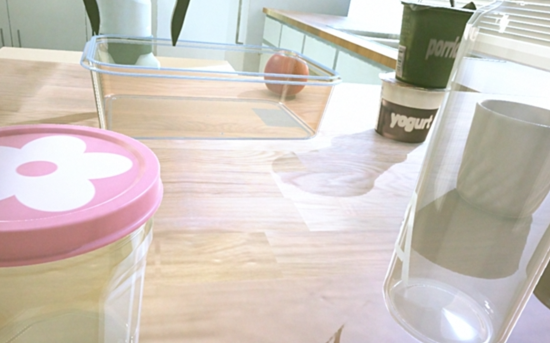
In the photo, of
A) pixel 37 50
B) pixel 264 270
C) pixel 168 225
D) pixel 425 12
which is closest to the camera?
pixel 264 270

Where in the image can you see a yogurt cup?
(413, 106)

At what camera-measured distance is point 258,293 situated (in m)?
0.24

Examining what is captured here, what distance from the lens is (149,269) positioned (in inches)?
9.53

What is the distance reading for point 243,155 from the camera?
1.375ft

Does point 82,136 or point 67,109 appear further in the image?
point 67,109

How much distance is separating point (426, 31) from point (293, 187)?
0.811ft

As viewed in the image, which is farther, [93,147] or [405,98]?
[405,98]

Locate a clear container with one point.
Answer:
[199, 73]

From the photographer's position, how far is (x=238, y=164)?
396 millimetres

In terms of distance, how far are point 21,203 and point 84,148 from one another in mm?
44

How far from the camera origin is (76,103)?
1.611 ft

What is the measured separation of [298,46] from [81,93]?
1.63 metres

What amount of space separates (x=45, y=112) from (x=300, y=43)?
1693 millimetres

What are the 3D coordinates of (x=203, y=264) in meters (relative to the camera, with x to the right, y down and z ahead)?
(-0.044, 0.058, 0.254)

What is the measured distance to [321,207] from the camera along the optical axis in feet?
1.12

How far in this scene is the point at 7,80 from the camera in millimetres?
539

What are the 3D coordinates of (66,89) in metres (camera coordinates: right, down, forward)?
(-0.276, -0.109, 0.537)

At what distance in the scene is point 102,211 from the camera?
0.390ft
